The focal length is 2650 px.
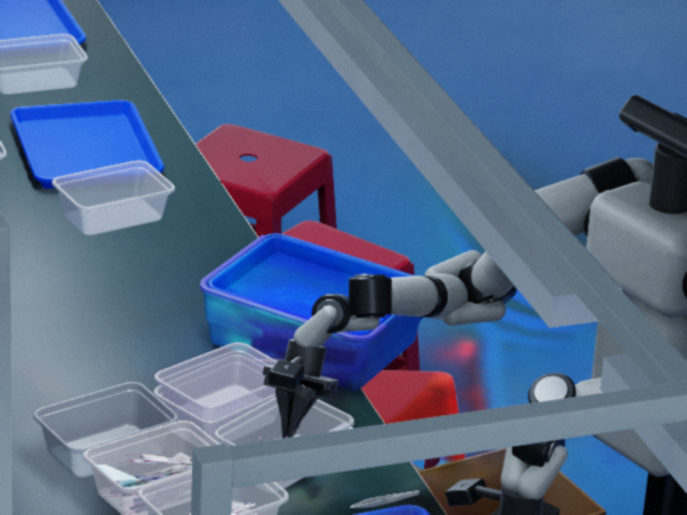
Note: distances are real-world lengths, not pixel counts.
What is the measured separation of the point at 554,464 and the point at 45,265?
137.2cm

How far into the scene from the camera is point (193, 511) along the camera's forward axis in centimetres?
240.3

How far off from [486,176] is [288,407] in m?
0.993

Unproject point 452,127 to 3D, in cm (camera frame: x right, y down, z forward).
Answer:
(12.7, -15.2, 309.0)

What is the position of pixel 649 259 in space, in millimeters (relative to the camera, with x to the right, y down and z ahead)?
(431, 2, 3727)

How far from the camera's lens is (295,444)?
7.874ft

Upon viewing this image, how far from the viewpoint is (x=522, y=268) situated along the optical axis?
2.865 meters

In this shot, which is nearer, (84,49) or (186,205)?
(186,205)

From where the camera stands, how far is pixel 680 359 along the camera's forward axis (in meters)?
2.635

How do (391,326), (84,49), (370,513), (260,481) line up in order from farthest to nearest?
(84,49) → (391,326) → (370,513) → (260,481)

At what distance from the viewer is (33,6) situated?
5.551 m

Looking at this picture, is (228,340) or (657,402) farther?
(228,340)

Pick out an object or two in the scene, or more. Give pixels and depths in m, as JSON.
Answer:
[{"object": "clear box", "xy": [135, 401], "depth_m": 4.103}]

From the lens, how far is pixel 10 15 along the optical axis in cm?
550.4

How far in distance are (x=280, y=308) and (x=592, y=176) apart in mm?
623

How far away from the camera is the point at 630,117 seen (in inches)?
147.29

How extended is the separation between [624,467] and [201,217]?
1253 millimetres

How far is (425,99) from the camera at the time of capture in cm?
315.7
